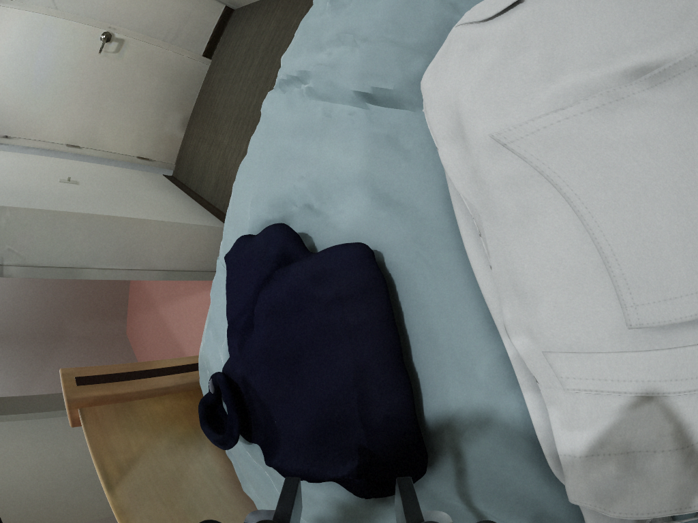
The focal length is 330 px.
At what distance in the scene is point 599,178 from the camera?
0.123 m

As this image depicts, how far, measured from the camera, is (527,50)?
0.142 metres

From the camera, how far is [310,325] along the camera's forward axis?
0.743ft

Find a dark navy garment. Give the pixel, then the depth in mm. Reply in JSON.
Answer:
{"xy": [331, 324], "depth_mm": 215}

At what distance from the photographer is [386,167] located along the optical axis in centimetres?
23.5

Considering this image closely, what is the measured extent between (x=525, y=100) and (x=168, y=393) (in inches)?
21.35

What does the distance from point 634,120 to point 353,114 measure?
0.714 ft

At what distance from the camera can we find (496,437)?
16.7cm

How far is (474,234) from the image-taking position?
17.2cm

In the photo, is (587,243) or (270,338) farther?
(270,338)

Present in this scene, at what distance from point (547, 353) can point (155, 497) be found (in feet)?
1.328

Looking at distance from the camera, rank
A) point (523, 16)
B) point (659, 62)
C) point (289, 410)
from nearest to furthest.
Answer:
1. point (659, 62)
2. point (523, 16)
3. point (289, 410)

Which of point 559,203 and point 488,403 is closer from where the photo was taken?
point 559,203

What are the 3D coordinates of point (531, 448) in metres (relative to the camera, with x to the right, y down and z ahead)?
(0.110, 0.113, 0.155)

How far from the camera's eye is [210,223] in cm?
158.1

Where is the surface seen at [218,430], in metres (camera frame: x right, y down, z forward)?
(-0.135, 0.174, 0.290)

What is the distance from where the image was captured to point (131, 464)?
0.281 meters

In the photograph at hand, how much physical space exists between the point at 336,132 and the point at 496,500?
0.314 meters
